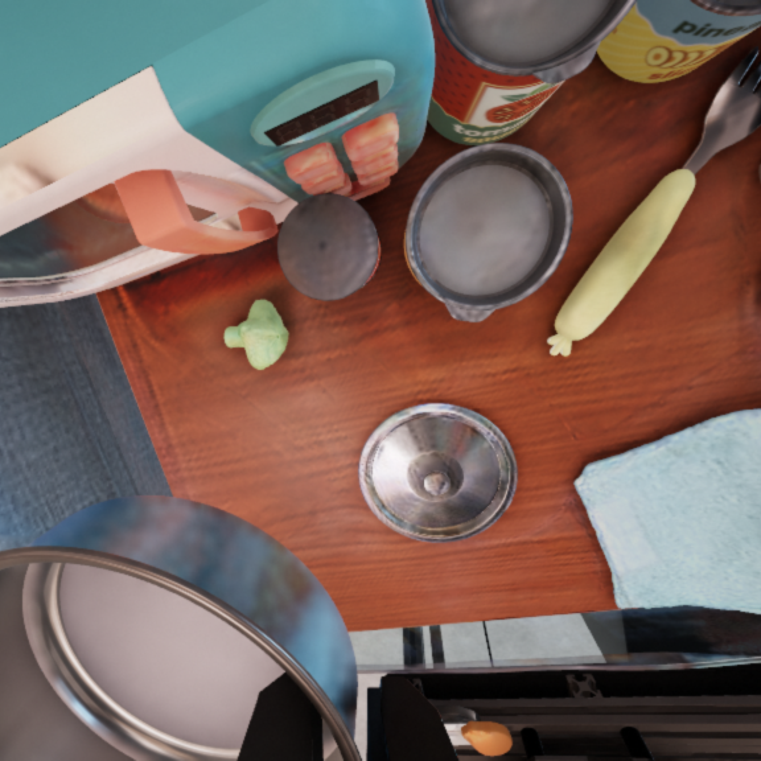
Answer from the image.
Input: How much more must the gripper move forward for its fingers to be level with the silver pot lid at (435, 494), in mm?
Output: 161
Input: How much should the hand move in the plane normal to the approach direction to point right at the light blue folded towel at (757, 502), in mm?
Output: right: 225, down: 26
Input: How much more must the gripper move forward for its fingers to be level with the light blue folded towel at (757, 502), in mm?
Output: 123
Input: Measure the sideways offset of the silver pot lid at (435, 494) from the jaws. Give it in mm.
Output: right: 67
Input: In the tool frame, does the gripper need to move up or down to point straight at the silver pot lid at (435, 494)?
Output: down
